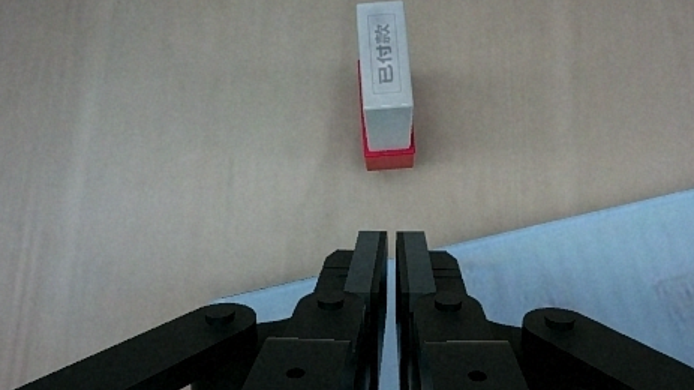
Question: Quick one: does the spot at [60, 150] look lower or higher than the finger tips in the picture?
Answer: higher

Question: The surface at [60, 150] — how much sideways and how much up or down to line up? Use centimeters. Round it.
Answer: left by 13, then up by 1

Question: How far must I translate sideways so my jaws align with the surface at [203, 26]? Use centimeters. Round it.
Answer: left by 8

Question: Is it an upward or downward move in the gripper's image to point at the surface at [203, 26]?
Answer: up

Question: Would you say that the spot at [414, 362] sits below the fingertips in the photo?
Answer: yes

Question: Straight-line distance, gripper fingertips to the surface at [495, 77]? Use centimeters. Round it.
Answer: 13

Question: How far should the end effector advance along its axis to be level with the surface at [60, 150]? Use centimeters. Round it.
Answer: 11

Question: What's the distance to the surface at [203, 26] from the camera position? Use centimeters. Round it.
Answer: 27

